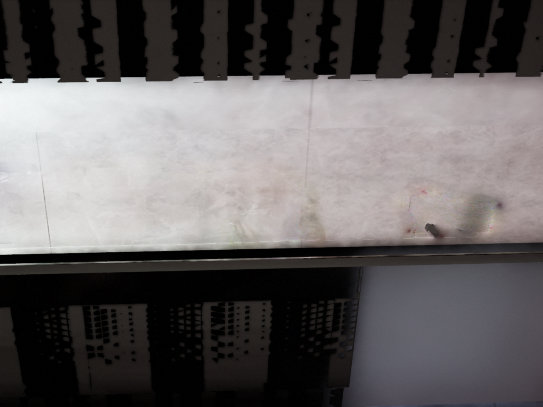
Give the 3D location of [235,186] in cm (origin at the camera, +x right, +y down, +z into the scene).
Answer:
(-11.6, -5.3, 377.5)

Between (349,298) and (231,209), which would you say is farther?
(349,298)

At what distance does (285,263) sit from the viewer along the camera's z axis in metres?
4.005

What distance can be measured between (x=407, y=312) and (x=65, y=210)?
1.280m

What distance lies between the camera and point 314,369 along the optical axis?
4399 millimetres

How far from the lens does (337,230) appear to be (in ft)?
12.908

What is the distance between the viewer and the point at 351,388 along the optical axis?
4488 millimetres

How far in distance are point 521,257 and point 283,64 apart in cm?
117.5

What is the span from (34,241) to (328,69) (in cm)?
114.1

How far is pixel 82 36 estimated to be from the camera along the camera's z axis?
336.0 centimetres

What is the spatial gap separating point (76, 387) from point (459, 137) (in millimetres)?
1720

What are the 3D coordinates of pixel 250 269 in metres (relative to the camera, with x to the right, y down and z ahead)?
(-0.070, 0.226, 4.030)

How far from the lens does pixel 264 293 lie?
13.490 feet

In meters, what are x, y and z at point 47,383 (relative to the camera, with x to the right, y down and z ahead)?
(-0.823, 0.661, 4.352)

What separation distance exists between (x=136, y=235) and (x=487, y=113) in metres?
1.197

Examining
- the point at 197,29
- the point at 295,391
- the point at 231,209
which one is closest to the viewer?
the point at 197,29

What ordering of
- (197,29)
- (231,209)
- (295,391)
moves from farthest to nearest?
(295,391)
(231,209)
(197,29)

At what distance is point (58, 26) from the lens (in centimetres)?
333.4

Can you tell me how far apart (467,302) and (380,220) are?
0.535m

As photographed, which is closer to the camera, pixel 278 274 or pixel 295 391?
pixel 278 274

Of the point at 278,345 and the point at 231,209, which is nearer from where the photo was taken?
the point at 231,209

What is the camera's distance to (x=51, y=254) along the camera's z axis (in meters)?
3.919

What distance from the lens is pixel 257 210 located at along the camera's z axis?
385.0 cm
